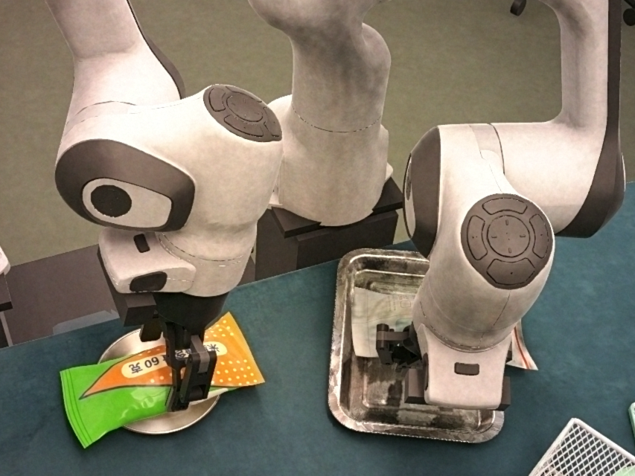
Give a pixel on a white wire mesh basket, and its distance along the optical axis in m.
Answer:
(630, 457), 0.827 m

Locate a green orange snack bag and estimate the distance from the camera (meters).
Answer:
[147, 372], 0.912 meters

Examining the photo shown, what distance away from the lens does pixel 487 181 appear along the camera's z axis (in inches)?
27.14

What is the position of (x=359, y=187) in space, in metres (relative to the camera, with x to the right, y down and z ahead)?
(0.052, -0.062, 1.109)

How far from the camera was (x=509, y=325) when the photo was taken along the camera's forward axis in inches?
28.26

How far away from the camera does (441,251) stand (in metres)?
0.695

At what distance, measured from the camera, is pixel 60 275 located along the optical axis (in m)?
1.759

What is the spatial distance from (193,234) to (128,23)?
0.605 feet

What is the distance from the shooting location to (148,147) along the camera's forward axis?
2.290 ft

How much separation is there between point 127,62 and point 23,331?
102.8 centimetres

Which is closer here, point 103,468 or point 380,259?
point 103,468

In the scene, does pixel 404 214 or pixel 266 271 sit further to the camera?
pixel 266 271

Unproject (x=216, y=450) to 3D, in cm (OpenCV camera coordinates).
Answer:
(-10.2, 21.5, 90.8)

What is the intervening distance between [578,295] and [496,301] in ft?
1.502

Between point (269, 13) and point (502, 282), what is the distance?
38.3 cm

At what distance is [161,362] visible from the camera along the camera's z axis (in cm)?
92.2

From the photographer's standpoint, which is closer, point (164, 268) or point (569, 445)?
point (164, 268)

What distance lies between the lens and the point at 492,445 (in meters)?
0.936

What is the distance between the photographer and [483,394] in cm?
76.3
